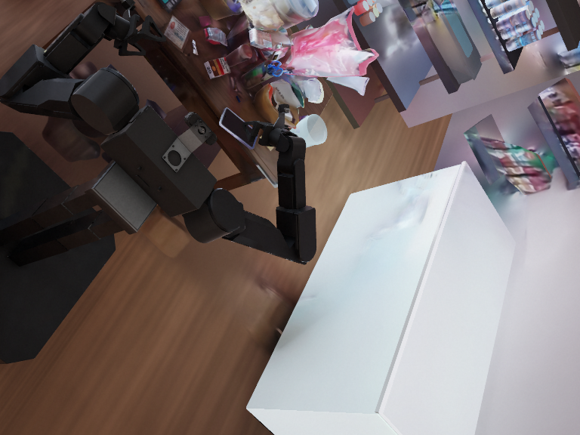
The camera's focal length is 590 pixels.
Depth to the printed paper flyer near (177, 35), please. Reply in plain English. Approximately 2.00 meters.
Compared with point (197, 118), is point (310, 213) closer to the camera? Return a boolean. False
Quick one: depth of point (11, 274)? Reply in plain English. Roughly 1.93 meters from the viewpoint.
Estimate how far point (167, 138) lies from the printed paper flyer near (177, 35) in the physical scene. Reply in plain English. roughly 0.70 meters
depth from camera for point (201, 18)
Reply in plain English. About 2.09 meters.
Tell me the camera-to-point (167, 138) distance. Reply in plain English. Roughly 1.44 meters.
